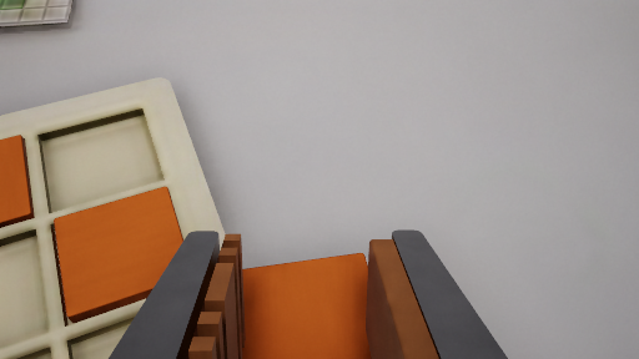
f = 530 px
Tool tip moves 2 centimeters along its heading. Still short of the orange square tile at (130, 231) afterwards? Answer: Yes.
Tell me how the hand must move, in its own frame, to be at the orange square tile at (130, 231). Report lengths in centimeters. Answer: It's 3.8 centimeters to the left, 1.1 centimeters down and 4.3 centimeters forward in the gripper's frame.
